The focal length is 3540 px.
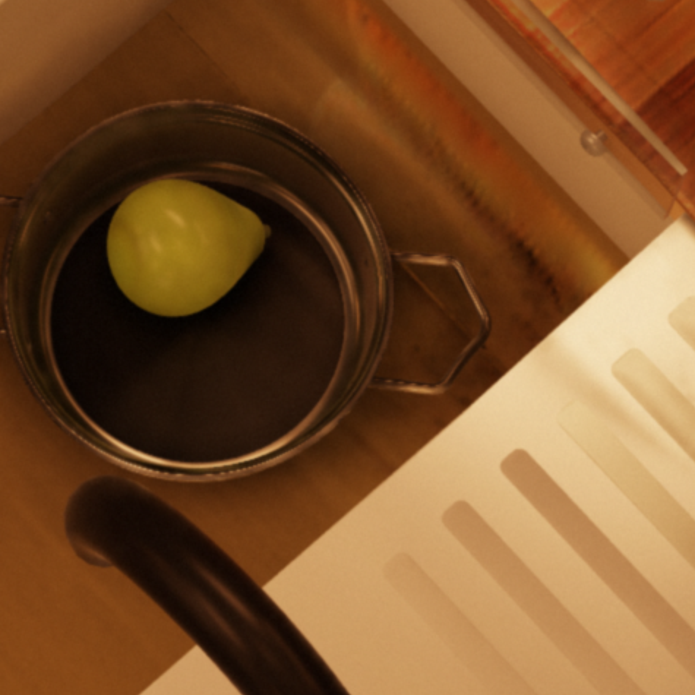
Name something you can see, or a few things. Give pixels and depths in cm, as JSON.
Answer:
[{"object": "pear", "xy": [161, 221], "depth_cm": 88.3}, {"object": "silver pot", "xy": [293, 363], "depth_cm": 90.9}]

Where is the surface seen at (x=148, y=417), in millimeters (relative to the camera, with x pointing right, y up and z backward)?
(-51, -18, -904)

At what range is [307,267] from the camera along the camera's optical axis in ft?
3.01

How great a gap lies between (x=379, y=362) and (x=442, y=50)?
0.262 feet

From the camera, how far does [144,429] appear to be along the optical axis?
90.3 cm

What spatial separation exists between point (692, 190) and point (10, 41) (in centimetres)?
17.4

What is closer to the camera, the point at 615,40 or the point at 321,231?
the point at 615,40

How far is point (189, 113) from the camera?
2.948 ft

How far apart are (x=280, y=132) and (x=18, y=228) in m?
0.07

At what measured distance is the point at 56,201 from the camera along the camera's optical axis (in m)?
0.90

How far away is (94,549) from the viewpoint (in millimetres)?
675

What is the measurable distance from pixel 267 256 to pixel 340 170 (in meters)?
0.04

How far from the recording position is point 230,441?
90.3 centimetres

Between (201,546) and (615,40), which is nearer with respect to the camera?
(201,546)

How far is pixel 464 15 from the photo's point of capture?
0.85 m

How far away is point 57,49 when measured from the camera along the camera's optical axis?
0.90 meters

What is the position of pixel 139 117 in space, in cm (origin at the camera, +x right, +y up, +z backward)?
(-5.3, 5.8, -89.6)
